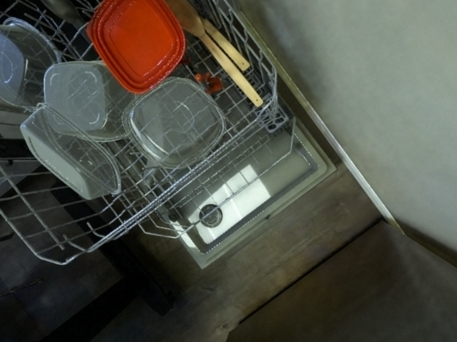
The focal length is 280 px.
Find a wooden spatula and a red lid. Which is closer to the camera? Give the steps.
Wooden spatula: at (221, 39), depth ≈ 61.3 cm
Red lid: at (150, 26), depth ≈ 51.3 cm
Depths: 51.3 < 61.3
Closer to the camera: red lid
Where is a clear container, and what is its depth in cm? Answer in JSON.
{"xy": [53, 129], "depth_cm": 51.6}
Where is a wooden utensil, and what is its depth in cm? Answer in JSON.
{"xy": [185, 12], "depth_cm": 60.3}
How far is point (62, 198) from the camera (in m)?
1.07
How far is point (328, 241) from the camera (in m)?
1.15
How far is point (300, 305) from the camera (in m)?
0.90
